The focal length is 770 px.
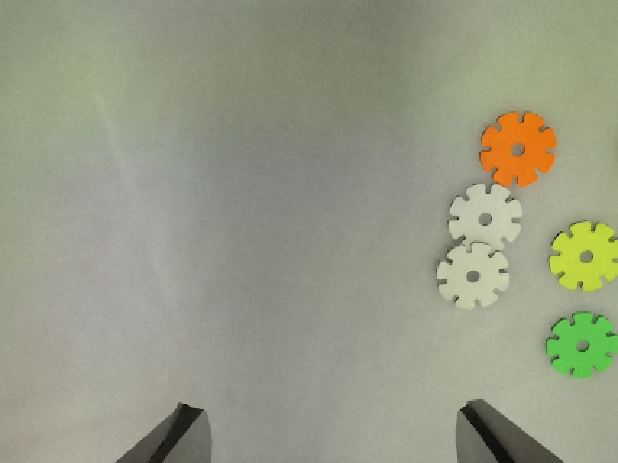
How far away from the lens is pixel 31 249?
1.132 feet

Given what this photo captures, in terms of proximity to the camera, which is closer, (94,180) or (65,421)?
(94,180)

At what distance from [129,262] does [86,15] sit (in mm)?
109

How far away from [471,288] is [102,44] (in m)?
0.19

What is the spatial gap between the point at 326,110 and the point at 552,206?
0.11 metres

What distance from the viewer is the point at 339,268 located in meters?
0.34

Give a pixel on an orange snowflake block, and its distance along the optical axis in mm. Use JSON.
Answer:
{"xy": [507, 159], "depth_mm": 324}

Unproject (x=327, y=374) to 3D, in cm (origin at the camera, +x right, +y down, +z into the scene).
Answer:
(0.9, 6.7, 35.8)

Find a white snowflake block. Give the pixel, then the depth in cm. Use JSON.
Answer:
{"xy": [471, 229], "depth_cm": 33.3}

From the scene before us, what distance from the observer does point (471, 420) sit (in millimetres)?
127

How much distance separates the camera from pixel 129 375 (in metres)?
0.36

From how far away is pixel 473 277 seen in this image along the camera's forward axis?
0.34m

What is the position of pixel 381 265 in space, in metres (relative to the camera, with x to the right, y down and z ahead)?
(0.032, 0.015, 0.342)

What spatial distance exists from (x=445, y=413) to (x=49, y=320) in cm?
19.0

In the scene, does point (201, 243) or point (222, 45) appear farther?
point (201, 243)

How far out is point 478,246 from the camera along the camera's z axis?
13.10 inches

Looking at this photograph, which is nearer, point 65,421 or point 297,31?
point 297,31

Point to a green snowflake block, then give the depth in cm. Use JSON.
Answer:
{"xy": [592, 334], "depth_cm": 34.5}

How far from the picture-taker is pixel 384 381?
0.36 meters

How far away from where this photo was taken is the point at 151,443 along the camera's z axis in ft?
0.39

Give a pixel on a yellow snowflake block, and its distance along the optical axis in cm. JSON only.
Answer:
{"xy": [570, 275], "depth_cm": 33.8}
